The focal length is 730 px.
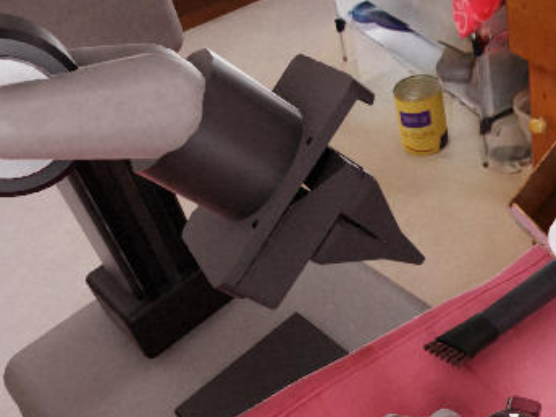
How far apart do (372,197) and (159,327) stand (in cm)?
71.0

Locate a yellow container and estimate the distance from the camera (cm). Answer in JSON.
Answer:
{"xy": [421, 130], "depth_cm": 143.3}

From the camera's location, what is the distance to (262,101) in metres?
0.296

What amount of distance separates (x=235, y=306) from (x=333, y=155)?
2.426 ft

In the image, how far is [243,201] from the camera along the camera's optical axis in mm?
298

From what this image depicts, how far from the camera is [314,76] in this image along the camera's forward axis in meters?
0.318

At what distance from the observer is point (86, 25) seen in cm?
63.2

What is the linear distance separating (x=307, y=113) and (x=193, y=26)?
193.5 cm

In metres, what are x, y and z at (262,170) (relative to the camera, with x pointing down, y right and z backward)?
(-0.015, -0.006, -0.292)

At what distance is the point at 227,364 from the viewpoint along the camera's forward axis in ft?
3.137

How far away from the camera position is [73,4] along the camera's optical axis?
0.618 meters

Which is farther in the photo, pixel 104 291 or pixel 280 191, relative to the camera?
pixel 104 291

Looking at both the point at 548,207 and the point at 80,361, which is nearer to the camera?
the point at 548,207

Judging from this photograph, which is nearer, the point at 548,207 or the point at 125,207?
the point at 548,207

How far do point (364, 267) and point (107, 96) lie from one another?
31.49 inches

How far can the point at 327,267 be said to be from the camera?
1039mm

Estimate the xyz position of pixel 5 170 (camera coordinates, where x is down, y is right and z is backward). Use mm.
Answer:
(-13, -90, -261)

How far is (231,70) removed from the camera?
293mm
